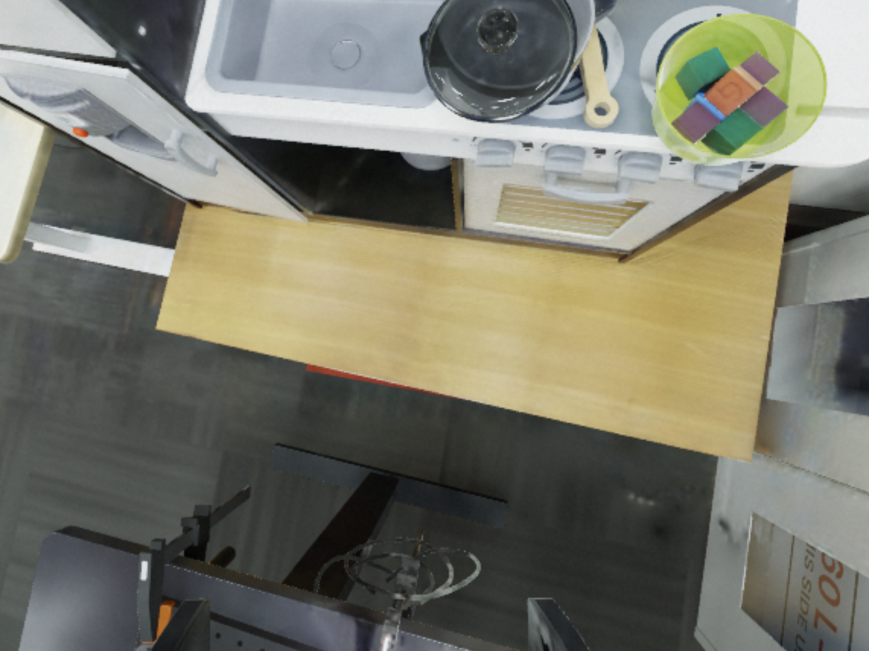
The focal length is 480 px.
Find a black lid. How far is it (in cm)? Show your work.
Position in the image: (489, 72)
Endpoints: (423, 47), (576, 47)
Size in pixels = 576 - 423 = 153 px
Real size: about 12.0 cm
Depth = focal length * real size / size in pixels = 480 * 12.0 / 153 = 37.6 cm
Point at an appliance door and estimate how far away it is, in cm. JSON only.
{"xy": [142, 116], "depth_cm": 54.1}
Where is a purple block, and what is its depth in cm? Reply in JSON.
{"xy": [760, 104], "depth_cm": 38.2}
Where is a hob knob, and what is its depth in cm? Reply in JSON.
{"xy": [630, 169], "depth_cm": 47.2}
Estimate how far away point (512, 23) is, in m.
0.36
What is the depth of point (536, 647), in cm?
12.5
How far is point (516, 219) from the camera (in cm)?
79.6
